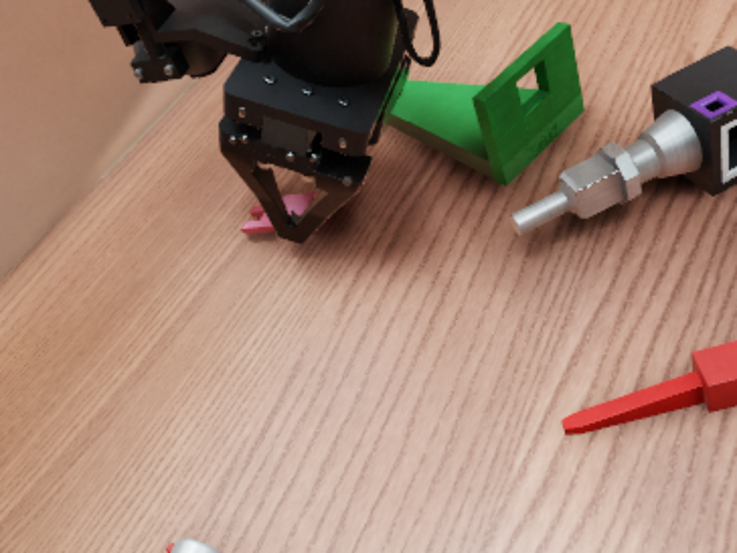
Say the depth of the stand @ (472, 120). Measure in mm. Answer: Around 427 millimeters.
Say the depth of the spot at pixel (75, 65). Measure in mm. Answer: Around 537 millimeters.
Say the depth of the spot at pixel (452, 375). Measure in mm. Answer: Around 318 millimeters.
Say the depth of the spot at pixel (517, 373). Measure in mm. Answer: Around 308 millimeters.
Say the depth of the spot at pixel (165, 477). Measure in mm. Answer: Around 333 millimeters.
